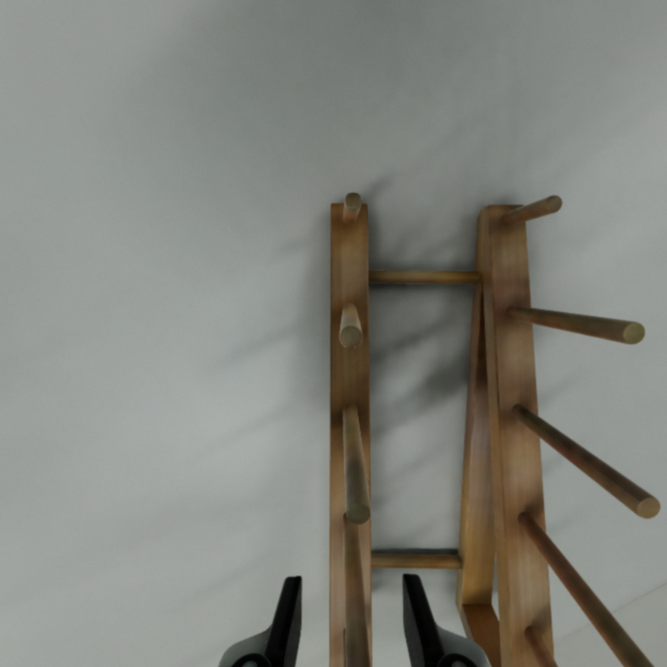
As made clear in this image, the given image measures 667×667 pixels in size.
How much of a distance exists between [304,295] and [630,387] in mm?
245

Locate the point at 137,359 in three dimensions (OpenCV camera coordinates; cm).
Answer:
(-14.0, 1.9, 23.9)

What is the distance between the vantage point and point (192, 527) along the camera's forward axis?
0.260 m

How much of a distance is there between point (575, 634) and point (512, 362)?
0.265 meters

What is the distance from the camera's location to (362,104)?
0.201 meters

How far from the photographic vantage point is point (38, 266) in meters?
0.231

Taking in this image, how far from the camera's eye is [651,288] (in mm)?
209

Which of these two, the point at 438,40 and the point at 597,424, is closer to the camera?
the point at 438,40

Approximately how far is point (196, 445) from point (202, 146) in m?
0.211

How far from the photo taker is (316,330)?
8.96 inches

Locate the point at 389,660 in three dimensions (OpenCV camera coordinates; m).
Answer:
(0.049, 0.277, 0.271)

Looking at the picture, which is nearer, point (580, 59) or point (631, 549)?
point (580, 59)

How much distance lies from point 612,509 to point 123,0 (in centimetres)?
48.8

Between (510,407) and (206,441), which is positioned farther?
(206,441)

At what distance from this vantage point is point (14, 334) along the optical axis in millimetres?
241

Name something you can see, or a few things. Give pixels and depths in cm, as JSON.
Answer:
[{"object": "wooden plate rack", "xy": [516, 520], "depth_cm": 17.3}]

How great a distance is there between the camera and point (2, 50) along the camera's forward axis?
0.688 feet

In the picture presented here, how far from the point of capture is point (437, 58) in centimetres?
19.4
